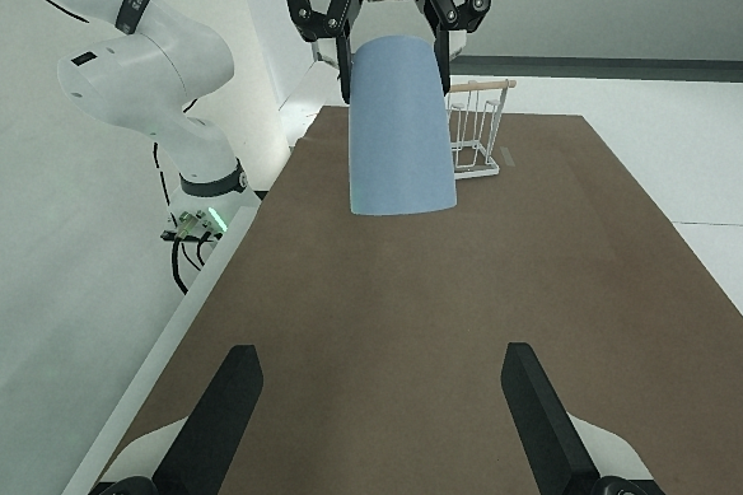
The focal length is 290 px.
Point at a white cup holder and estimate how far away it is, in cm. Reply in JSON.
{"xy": [473, 84], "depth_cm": 56.6}
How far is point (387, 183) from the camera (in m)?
0.180
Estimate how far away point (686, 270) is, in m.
0.481
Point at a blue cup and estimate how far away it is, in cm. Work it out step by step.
Position in the image: (406, 130)
Edges: (388, 35), (404, 213)
Size in the image = sqrt((404 - 388)**2 + (213 - 35)**2) = 179 px
True size ~ 10.6 cm
Depth = focal length * true size / size in the image = 290 * 10.6 / 179 = 17.2 cm
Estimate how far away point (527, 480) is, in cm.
30.7
